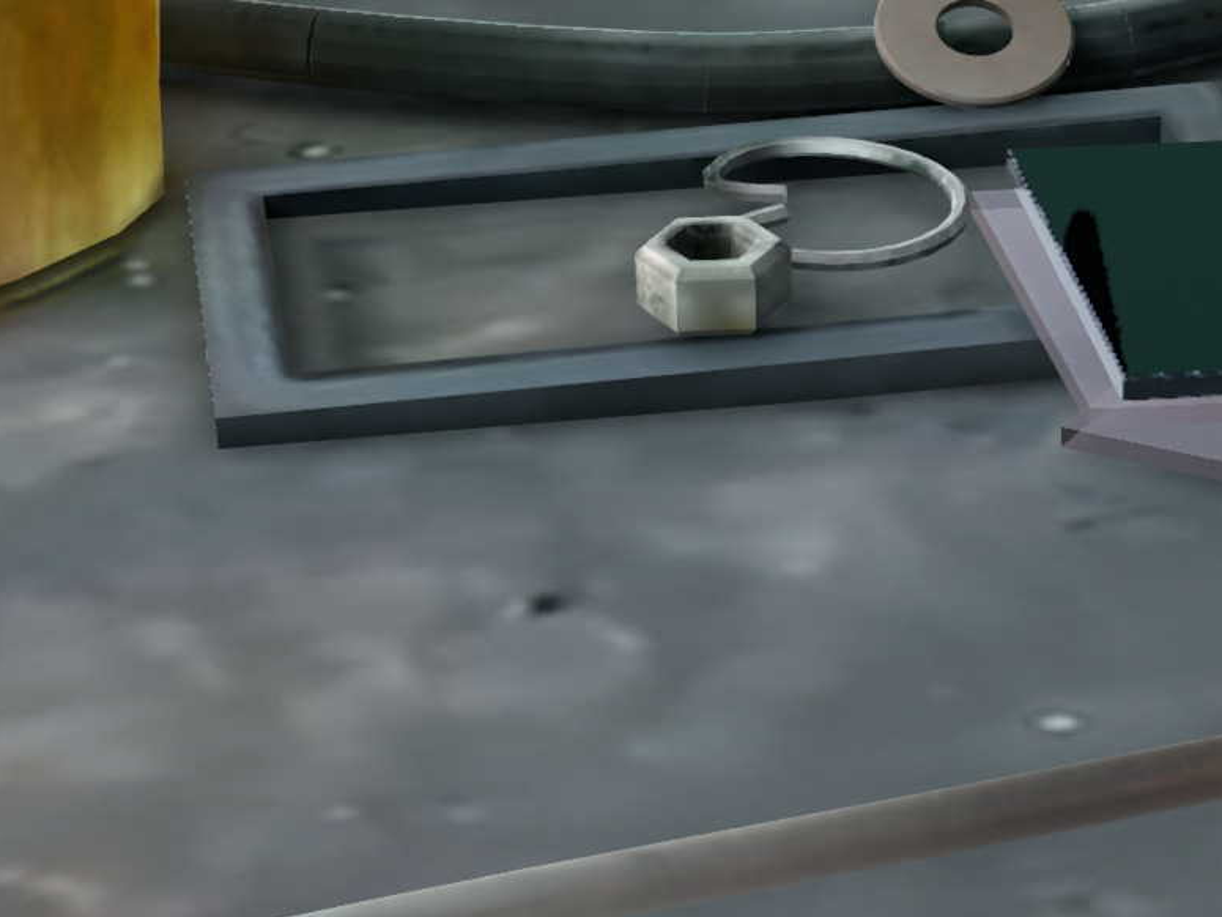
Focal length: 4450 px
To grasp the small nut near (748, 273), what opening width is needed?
1.7cm.

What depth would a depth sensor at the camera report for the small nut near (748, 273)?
46.8cm.

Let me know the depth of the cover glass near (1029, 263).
47.2cm.

